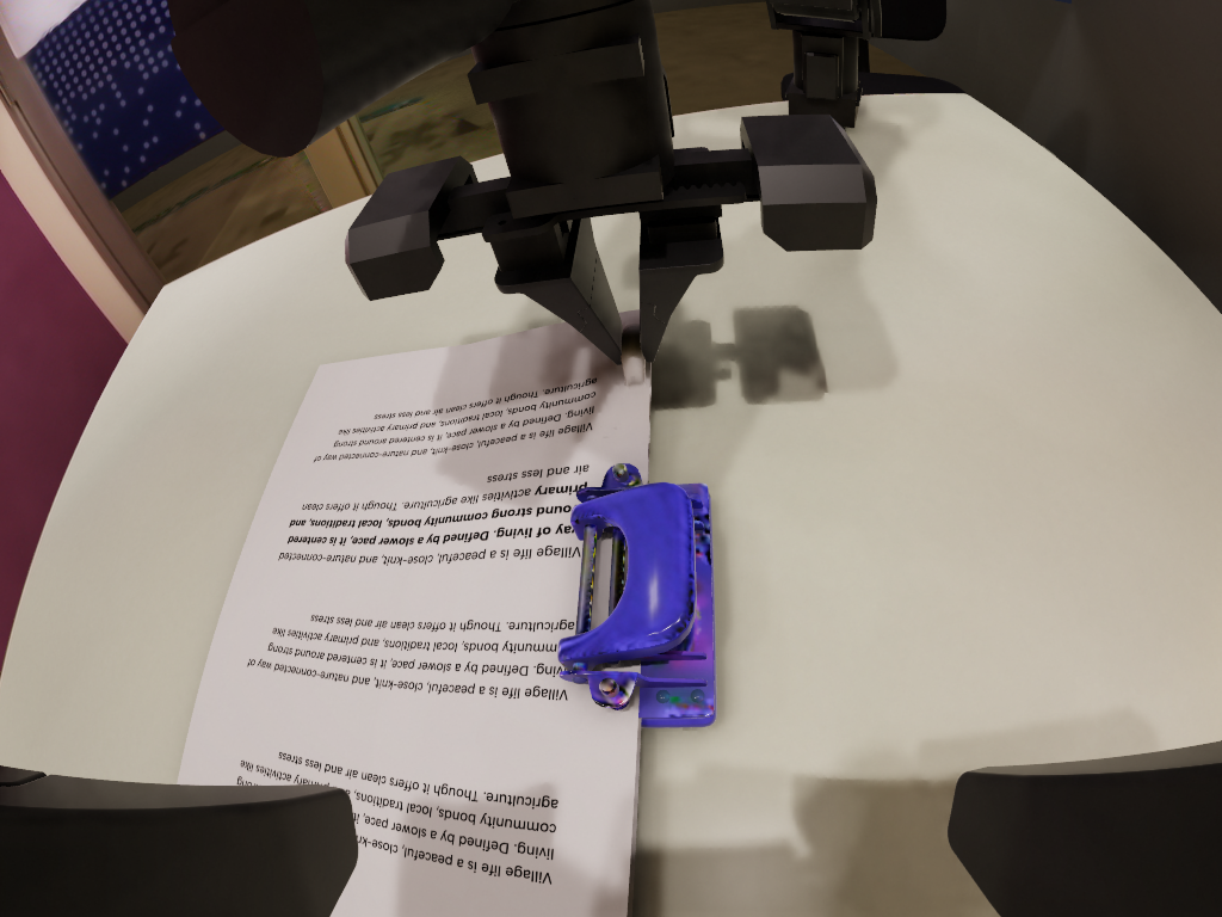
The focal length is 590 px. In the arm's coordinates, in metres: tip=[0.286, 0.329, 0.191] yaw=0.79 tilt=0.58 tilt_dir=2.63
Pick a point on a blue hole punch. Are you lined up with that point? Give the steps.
Blue hole punch: pixel (677, 653)
Going straight down, the gripper lands at: (701, 832)
Gap right in the image ≈ -0.004 m
Gap up in the image ≈ 0.059 m
Image right, in the arm's axes = (cos(yaw), sin(yaw)) = (cos(0.79), sin(0.79)) = (0.704, 0.710)
Image up, in the arm's axes = (-sin(yaw), cos(yaw)) = (-0.710, 0.704)
Move = gap right * image right + gap up * image up = -0.004 * (0.704, 0.710) + 0.059 * (-0.710, 0.704) = (-0.045, 0.039) m
Target = tip + move = (0.286, 0.329) + (-0.045, 0.039) = (0.241, 0.368) m
Distance to move = sqrt((-0.045)^2 + 0.039^2) = 0.060 m
Lined up (within 0.02 m)? 0.060 >= 0.02, so no
